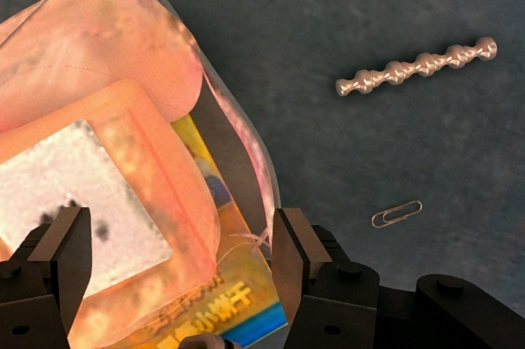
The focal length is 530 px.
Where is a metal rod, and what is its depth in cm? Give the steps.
Position in the image: (373, 77)
Opposite edges: (335, 89), (496, 45)
Apparent size = √((496 − 335)² + (89 − 45)²) = 167 px
Real size ≈ 8.2 cm
Depth = focal length × real size / apparent size = 530 × 8.2 / 167 = 26.0 cm
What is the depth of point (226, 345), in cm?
20.7
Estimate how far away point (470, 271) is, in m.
0.289
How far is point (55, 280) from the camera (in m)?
0.116
